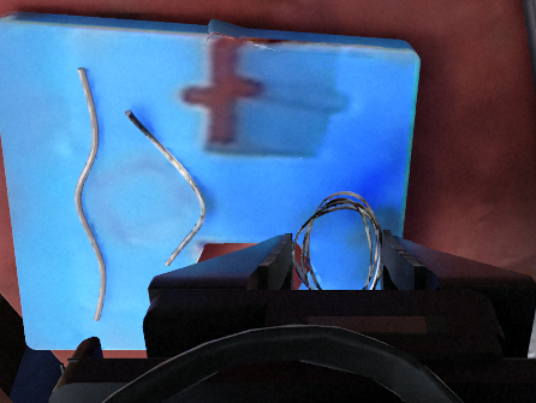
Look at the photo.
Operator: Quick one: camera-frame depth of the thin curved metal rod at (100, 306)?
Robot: Approximately 9.5 inches.
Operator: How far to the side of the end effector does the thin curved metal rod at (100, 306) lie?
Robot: Left 3.6 inches.
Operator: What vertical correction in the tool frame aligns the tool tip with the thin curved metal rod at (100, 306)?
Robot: Down 1.4 inches.
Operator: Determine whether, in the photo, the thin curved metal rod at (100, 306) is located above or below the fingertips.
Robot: Below.
